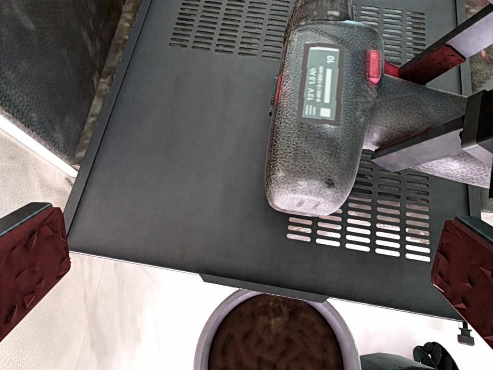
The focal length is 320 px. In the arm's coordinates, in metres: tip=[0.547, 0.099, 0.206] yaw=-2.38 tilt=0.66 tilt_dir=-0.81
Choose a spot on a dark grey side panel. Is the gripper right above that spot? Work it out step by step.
Dark grey side panel: at (194, 197)
Where the gripper would land: (248, 281)
Gap right in the picture ≈ -0.049 m
Gap up in the picture ≈ 0.067 m
Picture right, in the arm's axes = (cos(yaw), sin(yaw)) = (cos(-2.38), sin(-2.38)) = (-0.724, -0.690)
Picture up, in the arm's axes = (-sin(yaw), cos(yaw)) = (0.690, -0.724)
Move = gap right * picture right + gap up * picture up = -0.049 * (-0.724, -0.690) + 0.067 * (0.690, -0.724) = (0.082, -0.015) m
Goal = tip + move = (0.547, 0.099) + (0.082, -0.015) = (0.629, 0.084) m
Length of the move = sqrt(0.082^2 + (-0.015)^2) = 0.083 m
Lined up (within 0.02 m)? 0.083 >= 0.02, so no
